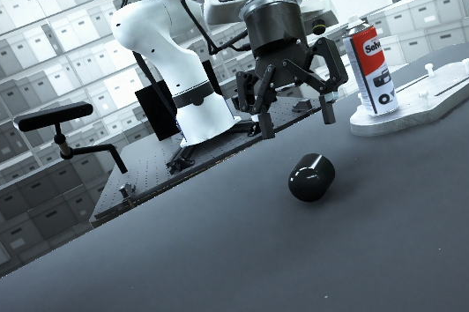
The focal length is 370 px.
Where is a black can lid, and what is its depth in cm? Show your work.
Pixel: (316, 183)
Endpoints: (297, 199), (325, 157)
Size in the image = √((325 − 297)² + (199 − 157)²) = 50 px
True size ≈ 6.6 cm
Depth = focal length × true size ÷ size in the image = 370 × 6.6 ÷ 50 = 48.8 cm
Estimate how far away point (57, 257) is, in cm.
70.9
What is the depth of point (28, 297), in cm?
58.6
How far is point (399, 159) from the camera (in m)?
0.488
